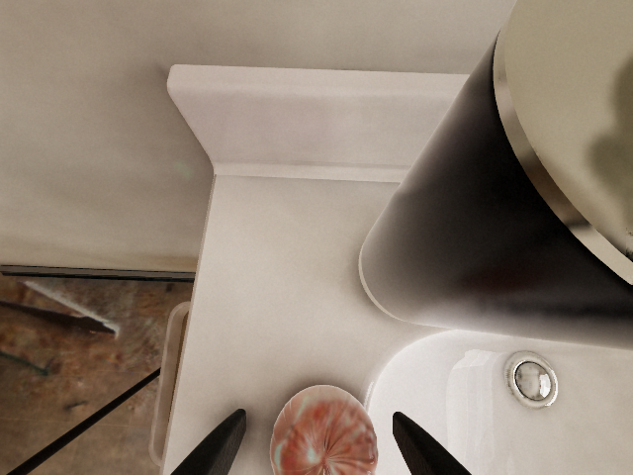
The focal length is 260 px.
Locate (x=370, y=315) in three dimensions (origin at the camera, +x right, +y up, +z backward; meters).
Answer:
(0.032, -0.046, -0.152)

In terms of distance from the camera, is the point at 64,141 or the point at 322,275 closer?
the point at 322,275

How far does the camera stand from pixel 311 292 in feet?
0.51

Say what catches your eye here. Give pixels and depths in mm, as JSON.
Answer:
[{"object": "basin stopper", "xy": [539, 385], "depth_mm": 256}]

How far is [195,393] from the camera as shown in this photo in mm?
141

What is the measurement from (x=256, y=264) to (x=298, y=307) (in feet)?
0.12

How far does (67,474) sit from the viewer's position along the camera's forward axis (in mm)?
854

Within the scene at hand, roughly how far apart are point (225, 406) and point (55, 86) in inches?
7.83

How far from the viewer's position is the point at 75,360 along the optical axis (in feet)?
3.12

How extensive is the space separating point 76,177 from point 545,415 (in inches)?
20.21

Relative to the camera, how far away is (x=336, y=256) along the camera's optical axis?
162mm

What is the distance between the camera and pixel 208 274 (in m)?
0.16

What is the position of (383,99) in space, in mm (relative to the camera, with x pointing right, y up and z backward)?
(32, 66, -121)

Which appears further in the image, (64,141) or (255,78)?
(64,141)

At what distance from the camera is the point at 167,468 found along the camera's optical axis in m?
0.13

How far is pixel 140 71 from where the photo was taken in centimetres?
13.0

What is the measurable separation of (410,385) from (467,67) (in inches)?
8.69

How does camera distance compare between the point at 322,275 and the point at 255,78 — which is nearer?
the point at 255,78
